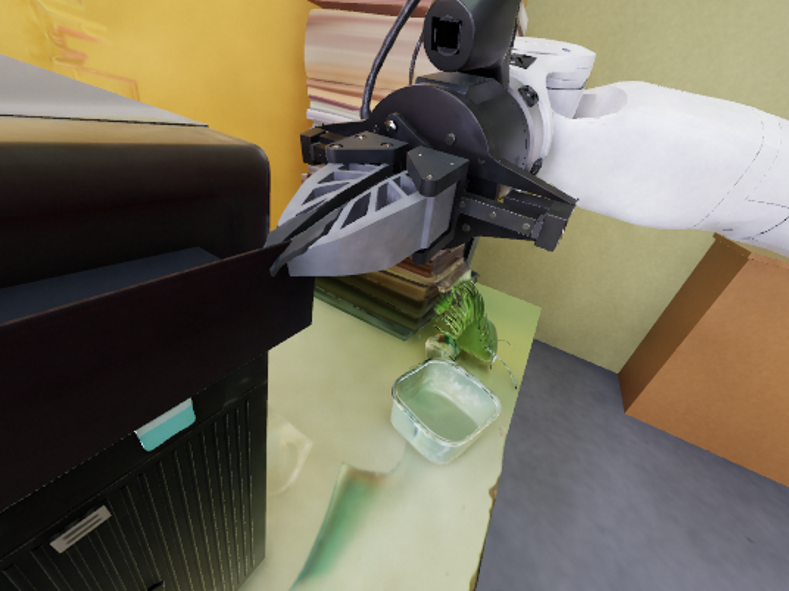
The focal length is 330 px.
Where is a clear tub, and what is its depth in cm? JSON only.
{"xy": [430, 390], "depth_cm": 58.2}
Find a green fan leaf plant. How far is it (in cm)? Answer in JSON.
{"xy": [471, 337], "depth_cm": 63.5}
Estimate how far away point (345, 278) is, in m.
0.711
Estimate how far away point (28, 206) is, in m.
0.088
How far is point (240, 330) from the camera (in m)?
0.103
